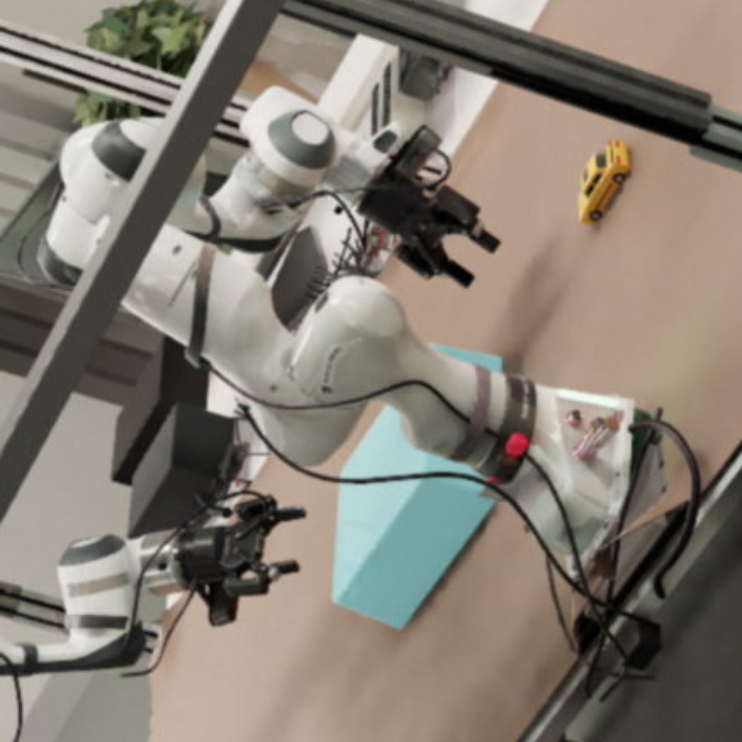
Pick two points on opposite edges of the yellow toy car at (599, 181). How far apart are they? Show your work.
Physical span: about 11.1 cm
Endpoints: (579, 214), (624, 143)
Span in pixels = sqrt((624 - 579)^2 + (214 - 143)^2) = 84 px
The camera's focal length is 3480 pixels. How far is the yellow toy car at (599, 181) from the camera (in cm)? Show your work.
Depth = focal length * physical span / span in pixels = 3480 * 11.1 / 84 = 459.9 cm
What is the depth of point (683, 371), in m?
3.95
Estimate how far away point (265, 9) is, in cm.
258.9
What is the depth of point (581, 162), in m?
4.52
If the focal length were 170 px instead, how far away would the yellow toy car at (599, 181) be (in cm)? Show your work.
Depth = focal length * physical span / span in pixels = 170 * 11.1 / 84 = 22.5 cm
